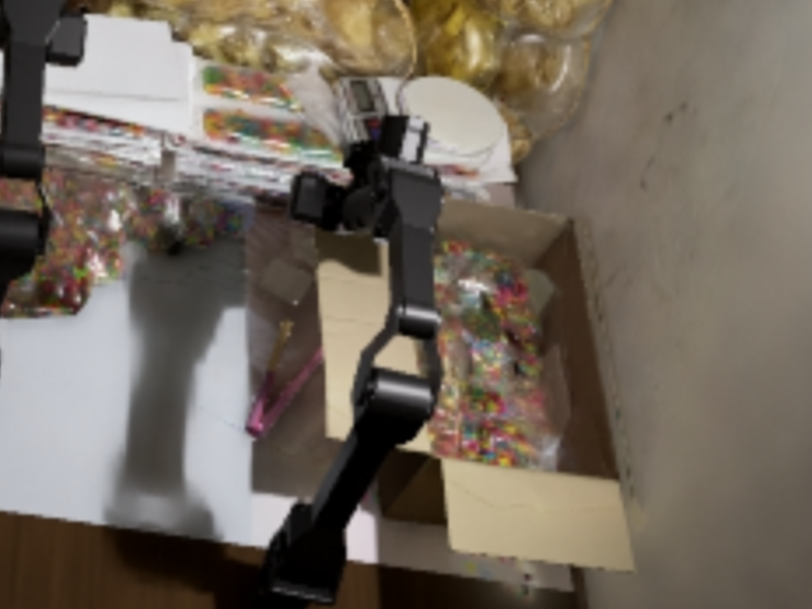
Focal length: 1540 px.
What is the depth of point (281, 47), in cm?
220.3
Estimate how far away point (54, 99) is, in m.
2.018
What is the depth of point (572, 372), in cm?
207.6
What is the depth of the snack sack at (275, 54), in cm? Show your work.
Actual span ≈ 25.5 cm
Opposite edges: (171, 29), (342, 70)
Apparent span = √((342 − 171)² + (70 − 29)²) = 176 px
Depth = focal length × actual span / apparent span = 1540 × 25.5 / 176 = 223.1 cm
